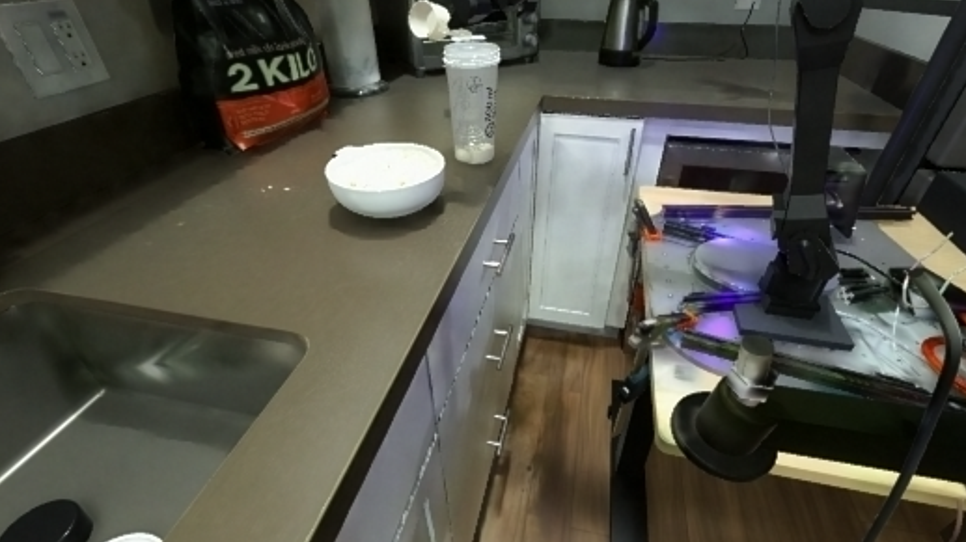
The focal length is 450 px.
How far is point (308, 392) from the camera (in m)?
0.39
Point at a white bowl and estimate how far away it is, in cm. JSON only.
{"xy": [381, 198], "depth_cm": 57.2}
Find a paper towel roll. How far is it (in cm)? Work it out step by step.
Pixel: (355, 47)
Opposite edges: (319, 23), (371, 12)
Apparent size = sqrt((371 - 319)^2 + (23 - 12)^2) = 53 px
True size: about 12.8 cm
Distance from the camera = focal length * true size / apparent size = 450 * 12.8 / 53 = 108.7 cm
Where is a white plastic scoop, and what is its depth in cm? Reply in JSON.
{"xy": [427, 21], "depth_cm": 68.8}
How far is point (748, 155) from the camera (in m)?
1.17
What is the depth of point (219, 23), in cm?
74.7
